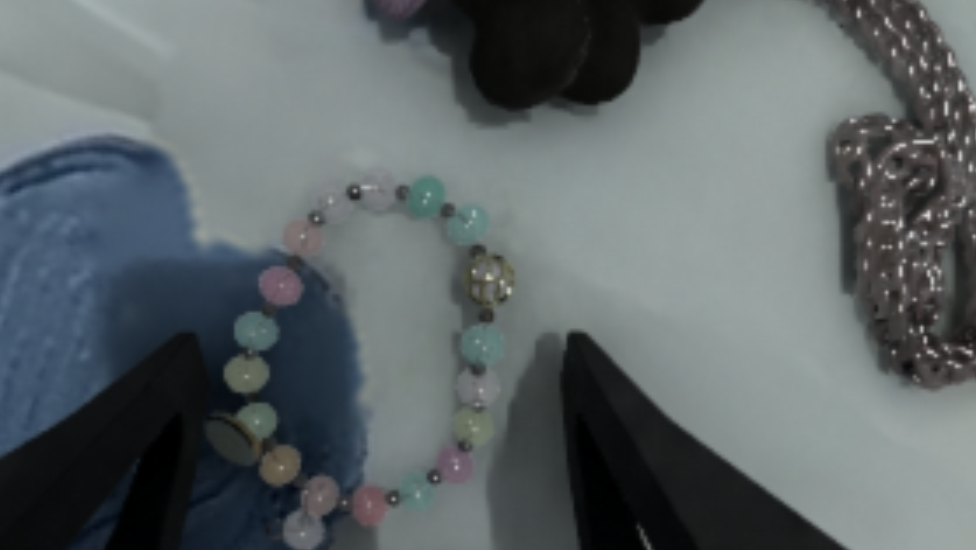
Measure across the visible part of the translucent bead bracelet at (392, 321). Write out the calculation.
Physical size ≈ 7.4 cm
Endpoints: (284, 538), (451, 203)
Apparent size = sqrt((451 - 284)^2 + (538 - 203)^2) = 374 px
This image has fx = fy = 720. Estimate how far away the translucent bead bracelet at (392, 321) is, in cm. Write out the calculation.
Depth = focal length * physical size / apparent size = 720 * 7.4 / 374 = 14.2 cm
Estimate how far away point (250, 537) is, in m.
0.15
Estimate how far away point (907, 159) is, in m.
0.14
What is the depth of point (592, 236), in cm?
14.2
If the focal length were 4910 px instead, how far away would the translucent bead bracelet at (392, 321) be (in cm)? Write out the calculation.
Depth = focal length * physical size / apparent size = 4910 * 7.4 / 374 = 97.1 cm
